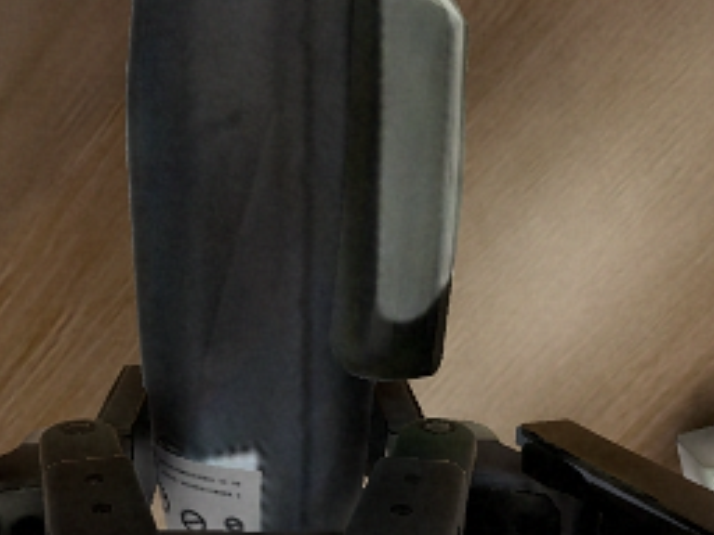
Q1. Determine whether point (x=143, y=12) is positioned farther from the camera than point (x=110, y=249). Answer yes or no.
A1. No.

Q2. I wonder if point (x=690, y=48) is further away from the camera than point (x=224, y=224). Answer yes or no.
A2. Yes.

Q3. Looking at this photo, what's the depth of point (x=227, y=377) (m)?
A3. Roughly 0.159m.

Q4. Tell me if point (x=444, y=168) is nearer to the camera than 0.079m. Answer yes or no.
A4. No.

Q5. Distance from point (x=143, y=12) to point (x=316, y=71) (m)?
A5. Roughly 0.031m.

